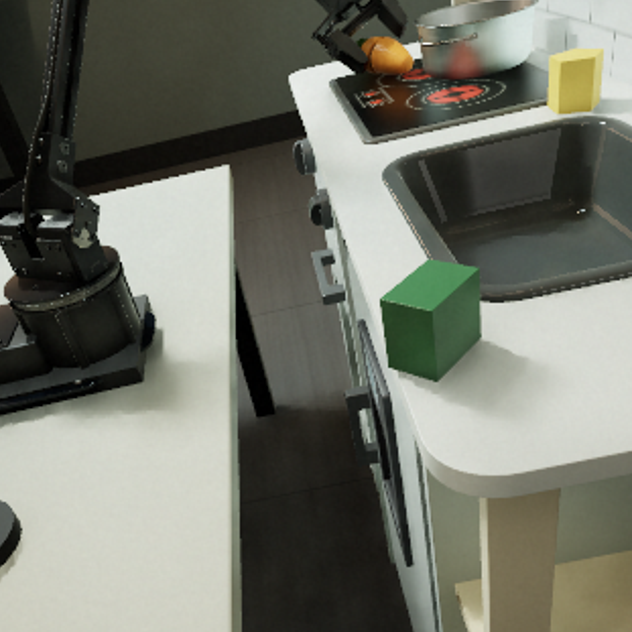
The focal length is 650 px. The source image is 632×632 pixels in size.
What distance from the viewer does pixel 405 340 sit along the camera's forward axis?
285mm

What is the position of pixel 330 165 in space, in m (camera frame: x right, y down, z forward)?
(0.010, -0.121, 0.564)

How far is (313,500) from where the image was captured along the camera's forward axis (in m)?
0.983

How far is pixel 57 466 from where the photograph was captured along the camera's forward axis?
1.526ft

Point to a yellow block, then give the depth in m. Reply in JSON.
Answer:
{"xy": [576, 94], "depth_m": 0.552}

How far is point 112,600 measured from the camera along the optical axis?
350mm

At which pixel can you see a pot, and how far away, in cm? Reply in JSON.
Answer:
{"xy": [466, 43], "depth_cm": 67.3}

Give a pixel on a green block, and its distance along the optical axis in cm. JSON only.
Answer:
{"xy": [441, 332], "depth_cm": 27.8}

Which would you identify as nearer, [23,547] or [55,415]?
[23,547]

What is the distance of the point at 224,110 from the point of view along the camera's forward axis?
8.706ft

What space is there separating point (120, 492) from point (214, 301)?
0.850ft

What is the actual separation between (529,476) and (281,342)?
1.182m

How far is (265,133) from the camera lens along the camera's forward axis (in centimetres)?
270.1

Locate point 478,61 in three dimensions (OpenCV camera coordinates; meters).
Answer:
(0.155, -0.240, 0.680)

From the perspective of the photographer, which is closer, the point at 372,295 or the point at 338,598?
the point at 372,295

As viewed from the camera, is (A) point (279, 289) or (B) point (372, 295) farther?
(A) point (279, 289)

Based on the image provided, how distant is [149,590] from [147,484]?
0.091 meters

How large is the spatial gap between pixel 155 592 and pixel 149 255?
50.0 cm

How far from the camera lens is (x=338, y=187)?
0.515 m

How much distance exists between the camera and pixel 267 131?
2699 millimetres
